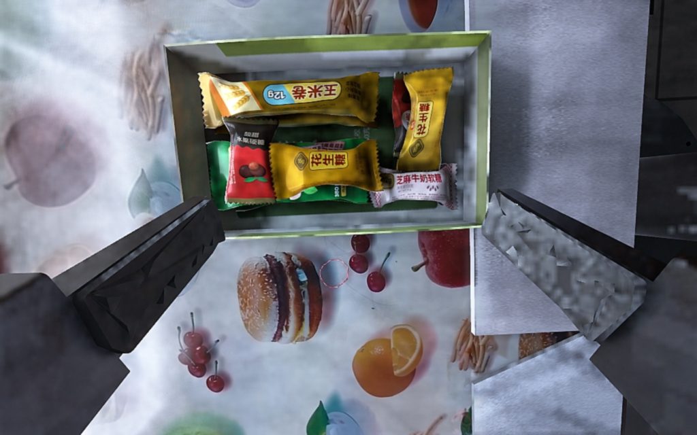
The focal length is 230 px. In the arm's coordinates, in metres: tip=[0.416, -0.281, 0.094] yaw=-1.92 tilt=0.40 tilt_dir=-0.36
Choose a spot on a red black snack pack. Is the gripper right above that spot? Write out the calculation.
Red black snack pack: pixel (251, 187)
Spot straight below the gripper: (348, 202)
Error right in the picture: about -0.077 m
Error up in the picture: about 0.015 m
Picture right, in the arm's axes = (cos(yaw), sin(yaw)) = (cos(-1.92), sin(-1.92)) = (-0.342, -0.940)
Picture up, in the arm's axes = (-sin(yaw), cos(yaw)) = (0.940, -0.342)
Move = error right * picture right + error up * picture up = -0.077 * (-0.342, -0.940) + 0.015 * (0.940, -0.342) = (0.040, 0.067) m
Target = tip + move = (0.416, -0.281) + (0.040, 0.067) = (0.456, -0.214) m
Length of the move = sqrt(0.040^2 + 0.067^2) = 0.078 m
Lined up (within 0.02 m)? 0.078 >= 0.02, so no
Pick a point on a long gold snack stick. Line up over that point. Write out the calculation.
Long gold snack stick: pixel (269, 94)
Spot straight below the gripper: (348, 202)
Error right in the picture: about -0.057 m
Error up in the picture: about 0.084 m
Picture right, in the arm's axes = (cos(yaw), sin(yaw)) = (cos(-1.92), sin(-1.92)) = (-0.342, -0.940)
Picture up, in the arm's axes = (-sin(yaw), cos(yaw)) = (0.940, -0.342)
Move = error right * picture right + error up * picture up = -0.057 * (-0.342, -0.940) + 0.084 * (0.940, -0.342) = (0.098, 0.025) m
Target = tip + move = (0.416, -0.281) + (0.098, 0.025) = (0.514, -0.256) m
Length of the move = sqrt(0.098^2 + 0.025^2) = 0.101 m
Lined up already (within 0.02 m)? 0.101 >= 0.02, so no
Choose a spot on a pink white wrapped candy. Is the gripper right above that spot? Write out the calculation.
Pink white wrapped candy: pixel (395, 189)
Spot straight below the gripper: (348, 202)
Error right in the picture: about 0.038 m
Error up in the picture: about 0.011 m
Picture right, in the arm's axes = (cos(yaw), sin(yaw)) = (cos(-1.92), sin(-1.92)) = (-0.342, -0.940)
Picture up, in the arm's axes = (-sin(yaw), cos(yaw)) = (0.940, -0.342)
Move = error right * picture right + error up * picture up = 0.038 * (-0.342, -0.940) + 0.011 * (0.940, -0.342) = (-0.003, -0.039) m
Target = tip + move = (0.416, -0.281) + (-0.003, -0.039) = (0.413, -0.320) m
Length of the move = sqrt((-0.003)^2 + (-0.039)^2) = 0.039 m
Lined up (within 0.02 m)? 0.039 >= 0.02, so no
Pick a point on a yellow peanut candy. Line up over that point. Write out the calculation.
Yellow peanut candy: pixel (423, 149)
Spot straight below the gripper: (348, 202)
Error right in the picture: about 0.065 m
Error up in the picture: about 0.045 m
Picture right, in the arm's axes = (cos(yaw), sin(yaw)) = (cos(-1.92), sin(-1.92)) = (-0.342, -0.940)
Picture up, in the arm's axes = (-sin(yaw), cos(yaw)) = (0.940, -0.342)
Move = error right * picture right + error up * picture up = 0.065 * (-0.342, -0.940) + 0.045 * (0.940, -0.342) = (0.020, -0.076) m
Target = tip + move = (0.416, -0.281) + (0.020, -0.076) = (0.436, -0.357) m
Length of the move = sqrt(0.020^2 + (-0.076)^2) = 0.079 m
Lined up already (within 0.02 m)? 0.079 >= 0.02, so no
